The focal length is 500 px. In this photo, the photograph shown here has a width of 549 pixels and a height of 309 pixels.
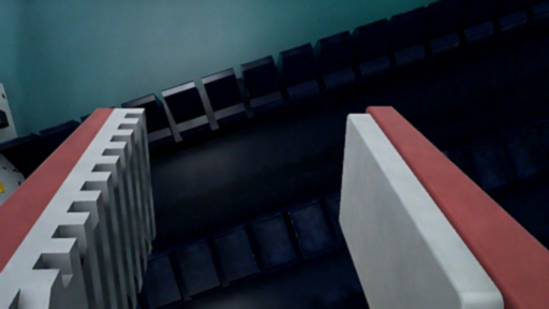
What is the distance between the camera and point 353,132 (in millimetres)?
68

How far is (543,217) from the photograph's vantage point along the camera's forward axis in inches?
8.70

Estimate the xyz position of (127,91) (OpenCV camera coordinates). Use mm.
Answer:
(-67, -28, 229)

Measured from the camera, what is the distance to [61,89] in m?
0.23

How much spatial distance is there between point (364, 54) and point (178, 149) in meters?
0.09

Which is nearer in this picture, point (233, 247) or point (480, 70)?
point (233, 247)

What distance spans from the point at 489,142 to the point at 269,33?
0.11m

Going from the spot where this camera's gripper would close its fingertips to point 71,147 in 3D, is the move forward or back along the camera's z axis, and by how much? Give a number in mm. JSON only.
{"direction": "back", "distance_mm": 18}

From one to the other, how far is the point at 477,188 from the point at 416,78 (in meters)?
0.19

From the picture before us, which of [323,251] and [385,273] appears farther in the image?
[323,251]

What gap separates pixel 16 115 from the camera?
226 millimetres

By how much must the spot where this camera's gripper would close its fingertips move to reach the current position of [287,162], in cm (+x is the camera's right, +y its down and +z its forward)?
(1.0, 0.1, 14.7)

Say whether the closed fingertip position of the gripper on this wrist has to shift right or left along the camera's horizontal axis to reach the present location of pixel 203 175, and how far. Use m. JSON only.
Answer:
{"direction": "left", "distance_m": 0.027}

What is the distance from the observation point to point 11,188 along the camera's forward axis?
0.618 feet

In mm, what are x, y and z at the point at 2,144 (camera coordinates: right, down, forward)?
(-101, -4, 187)

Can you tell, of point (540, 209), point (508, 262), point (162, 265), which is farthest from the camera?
point (540, 209)

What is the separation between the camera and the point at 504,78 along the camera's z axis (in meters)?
0.23

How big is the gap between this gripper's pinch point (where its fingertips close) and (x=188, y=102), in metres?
0.13

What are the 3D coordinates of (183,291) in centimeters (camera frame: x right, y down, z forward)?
(-3.6, 5.5, 20.2)

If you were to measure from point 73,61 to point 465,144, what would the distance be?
0.18 meters

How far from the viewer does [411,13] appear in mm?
198

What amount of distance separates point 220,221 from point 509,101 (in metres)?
0.14

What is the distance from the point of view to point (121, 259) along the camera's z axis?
0.06 meters

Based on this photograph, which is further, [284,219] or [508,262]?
[284,219]

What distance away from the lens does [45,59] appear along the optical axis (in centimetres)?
23.0

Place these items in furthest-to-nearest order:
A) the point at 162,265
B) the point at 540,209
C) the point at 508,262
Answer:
the point at 540,209 > the point at 162,265 > the point at 508,262
